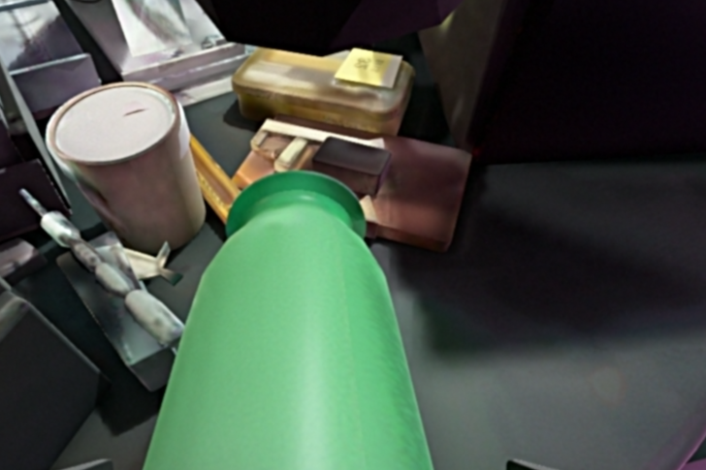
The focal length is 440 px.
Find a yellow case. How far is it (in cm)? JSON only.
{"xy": [372, 87], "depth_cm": 26.2}
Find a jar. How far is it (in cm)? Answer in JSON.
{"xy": [150, 215], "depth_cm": 19.7}
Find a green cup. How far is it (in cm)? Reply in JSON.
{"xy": [247, 440], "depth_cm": 8.8}
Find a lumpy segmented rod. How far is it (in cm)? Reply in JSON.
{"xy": [166, 321], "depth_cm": 16.0}
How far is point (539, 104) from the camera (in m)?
0.216
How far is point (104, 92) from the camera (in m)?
0.193
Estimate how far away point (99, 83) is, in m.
0.278
